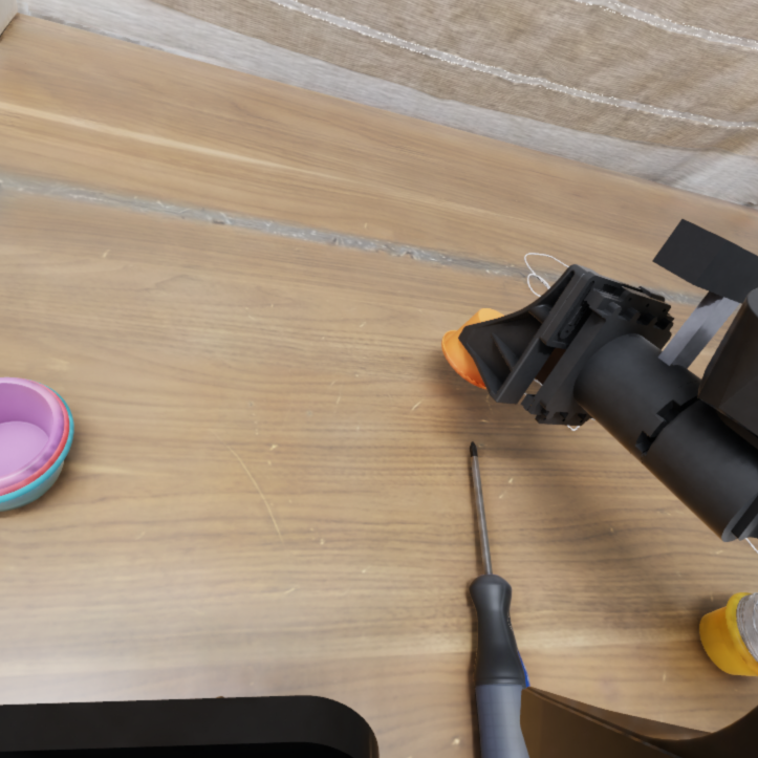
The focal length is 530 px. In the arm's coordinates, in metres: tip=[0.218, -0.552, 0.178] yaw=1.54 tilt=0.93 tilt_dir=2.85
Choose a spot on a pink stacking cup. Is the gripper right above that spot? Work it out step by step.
Pink stacking cup: pixel (13, 488)
Going straight down, the gripper lands at: (249, 720)
Error right in the image ≈ -0.141 m
Error up in the image ≈ 0.099 m
Image right, in the arm's axes = (cos(yaw), sin(yaw)) = (cos(1.54), sin(1.54)) = (0.031, 1.000)
Image up, in the arm's axes = (-sin(yaw), cos(yaw)) = (-1.000, 0.031)
Move = error right × image right + error up × image up = -0.141 × (0.031, 1.000) + 0.099 × (-1.000, 0.031) = (-0.103, -0.138) m
New position = tip + move = (0.218, -0.552) + (-0.103, -0.138) = (0.115, -0.690) m
Distance to move = √((-0.103)² + (-0.138)²) = 0.172 m
Lined up (within 0.02 m)? 0.172 ≥ 0.02, so no
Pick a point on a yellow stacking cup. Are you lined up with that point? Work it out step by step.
Yellow stacking cup: pixel (726, 648)
Going straight down, the gripper lands at: (249, 720)
Error right in the image ≈ 0.333 m
Error up in the image ≈ 0.034 m
Image right, in the arm's axes = (cos(yaw), sin(yaw)) = (cos(1.54), sin(1.54)) = (0.031, 1.000)
Image up, in the arm's axes = (-sin(yaw), cos(yaw)) = (-1.000, 0.031)
Move = error right × image right + error up × image up = 0.333 × (0.031, 1.000) + 0.034 × (-1.000, 0.031) = (-0.024, 0.334) m
New position = tip + move = (0.218, -0.552) + (-0.024, 0.334) = (0.194, -0.218) m
Distance to move = √((-0.024)² + 0.334²) = 0.335 m
Lined up (within 0.02 m)? 0.335 ≥ 0.02, so no
